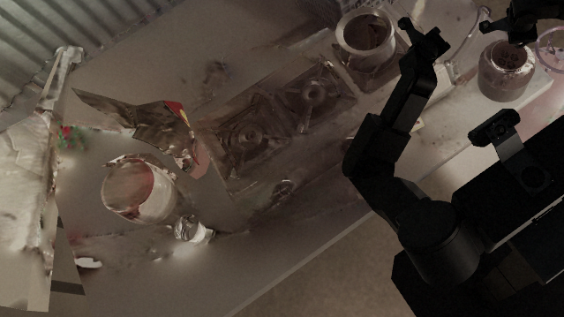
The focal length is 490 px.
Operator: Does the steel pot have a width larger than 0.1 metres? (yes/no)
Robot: yes
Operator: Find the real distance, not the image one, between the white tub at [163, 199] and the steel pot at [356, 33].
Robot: roughly 0.78 metres
